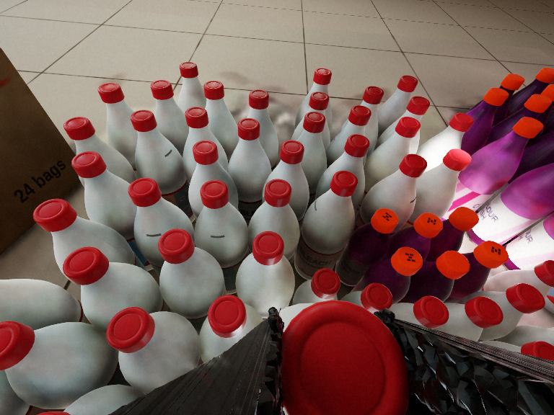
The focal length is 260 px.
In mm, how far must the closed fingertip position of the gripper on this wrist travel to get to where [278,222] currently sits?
225

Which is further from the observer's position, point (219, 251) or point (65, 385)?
point (219, 251)

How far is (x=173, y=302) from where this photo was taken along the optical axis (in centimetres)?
27.1

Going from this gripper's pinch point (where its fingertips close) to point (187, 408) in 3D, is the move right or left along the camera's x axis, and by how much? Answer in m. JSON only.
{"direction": "left", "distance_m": 0.022}

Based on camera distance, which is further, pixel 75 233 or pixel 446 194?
pixel 446 194

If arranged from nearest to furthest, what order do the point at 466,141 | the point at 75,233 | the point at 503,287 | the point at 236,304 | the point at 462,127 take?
the point at 236,304 → the point at 75,233 → the point at 503,287 → the point at 462,127 → the point at 466,141

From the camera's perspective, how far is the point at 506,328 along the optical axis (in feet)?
0.993

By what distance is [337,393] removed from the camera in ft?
0.175

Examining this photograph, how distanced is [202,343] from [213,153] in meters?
0.198

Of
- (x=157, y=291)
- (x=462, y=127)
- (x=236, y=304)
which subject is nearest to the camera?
(x=236, y=304)

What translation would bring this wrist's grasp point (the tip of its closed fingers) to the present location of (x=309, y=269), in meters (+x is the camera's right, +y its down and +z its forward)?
(0.037, 0.061, 0.339)

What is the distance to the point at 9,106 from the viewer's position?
0.389m

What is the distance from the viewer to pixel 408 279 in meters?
0.315

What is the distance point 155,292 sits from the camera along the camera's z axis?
0.287m

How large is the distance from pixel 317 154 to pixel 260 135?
0.094m

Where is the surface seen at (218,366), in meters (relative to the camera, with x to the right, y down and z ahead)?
(-0.008, 0.021, 0.034)

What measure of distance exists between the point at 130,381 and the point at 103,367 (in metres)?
0.043

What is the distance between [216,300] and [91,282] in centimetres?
10.8

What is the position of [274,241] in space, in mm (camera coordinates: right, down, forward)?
(-2, 31, 240)

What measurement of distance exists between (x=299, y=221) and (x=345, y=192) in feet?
0.389

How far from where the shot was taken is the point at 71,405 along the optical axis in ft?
0.646

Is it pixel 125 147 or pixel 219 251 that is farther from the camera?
pixel 125 147

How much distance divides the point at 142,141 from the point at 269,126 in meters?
0.180

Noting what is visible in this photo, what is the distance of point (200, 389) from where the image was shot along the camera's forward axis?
2.8cm

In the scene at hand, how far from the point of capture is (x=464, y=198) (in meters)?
0.474

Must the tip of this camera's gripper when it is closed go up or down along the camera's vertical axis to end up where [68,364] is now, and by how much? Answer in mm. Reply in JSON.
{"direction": "down", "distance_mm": 91}

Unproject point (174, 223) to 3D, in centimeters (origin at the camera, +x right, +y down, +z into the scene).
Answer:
(-11.8, 1.9, 30.6)
